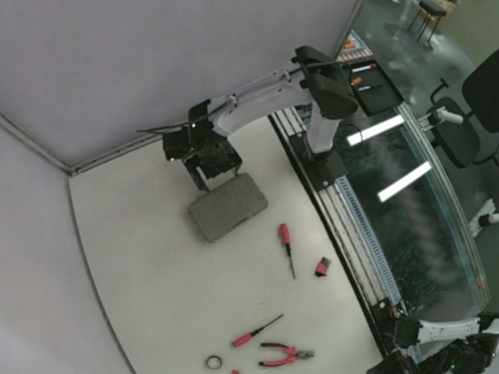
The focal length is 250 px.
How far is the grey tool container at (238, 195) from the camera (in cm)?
67.1
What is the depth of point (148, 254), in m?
0.634
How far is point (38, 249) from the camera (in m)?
0.422
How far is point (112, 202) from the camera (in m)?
0.669
